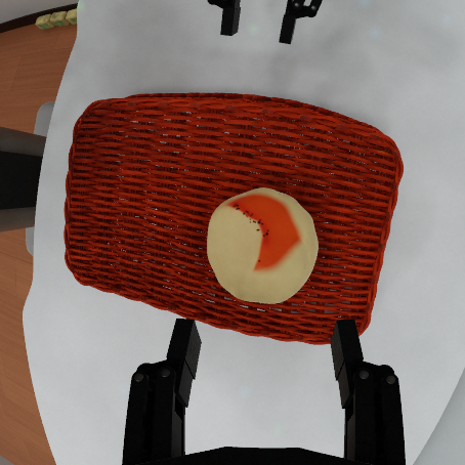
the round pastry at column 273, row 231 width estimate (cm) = 5.6
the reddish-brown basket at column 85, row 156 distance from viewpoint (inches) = 6.9
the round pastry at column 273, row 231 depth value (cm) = 12.9
